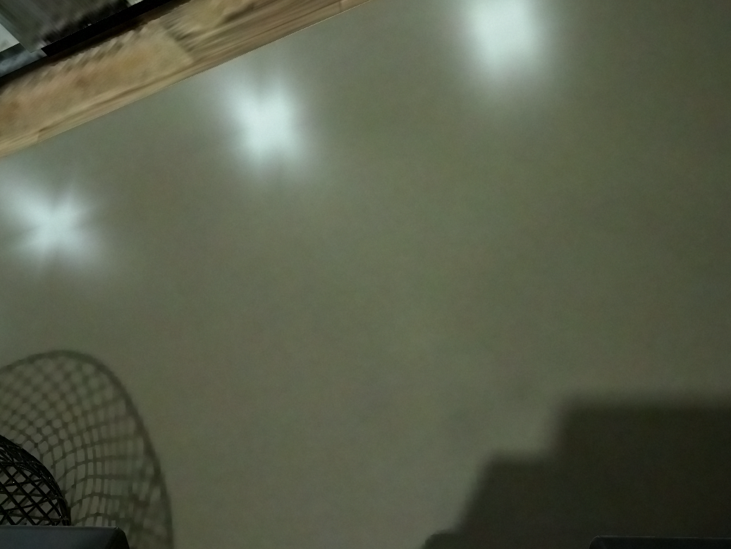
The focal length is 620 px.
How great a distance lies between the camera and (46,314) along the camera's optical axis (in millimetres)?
342

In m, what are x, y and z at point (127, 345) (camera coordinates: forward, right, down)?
(0.308, -0.121, 0.036)

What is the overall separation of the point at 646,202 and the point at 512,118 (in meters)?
0.076

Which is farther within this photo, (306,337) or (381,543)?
(306,337)

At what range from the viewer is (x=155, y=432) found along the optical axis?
0.902ft

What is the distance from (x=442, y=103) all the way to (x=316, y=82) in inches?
3.29

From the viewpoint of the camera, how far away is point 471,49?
32.4cm

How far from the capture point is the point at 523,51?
1.017 ft

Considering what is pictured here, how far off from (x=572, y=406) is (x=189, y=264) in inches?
7.91

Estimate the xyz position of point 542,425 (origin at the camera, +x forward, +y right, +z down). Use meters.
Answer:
(0.217, 0.062, 0.053)

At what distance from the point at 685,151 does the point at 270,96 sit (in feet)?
0.733

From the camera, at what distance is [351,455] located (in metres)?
0.237

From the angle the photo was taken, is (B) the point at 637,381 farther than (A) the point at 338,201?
No

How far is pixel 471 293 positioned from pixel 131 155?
248mm

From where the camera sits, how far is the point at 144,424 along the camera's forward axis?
0.279m

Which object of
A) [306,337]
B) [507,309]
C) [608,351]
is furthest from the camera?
[306,337]

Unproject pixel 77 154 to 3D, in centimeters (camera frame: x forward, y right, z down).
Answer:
(41.2, -19.5, -8.1)

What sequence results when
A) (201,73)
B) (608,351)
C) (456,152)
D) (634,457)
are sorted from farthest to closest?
(201,73) > (456,152) > (608,351) > (634,457)

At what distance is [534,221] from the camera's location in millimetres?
260

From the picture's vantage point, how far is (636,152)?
25.9 centimetres

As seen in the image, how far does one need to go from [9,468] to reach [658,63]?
0.357 m

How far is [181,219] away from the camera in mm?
341
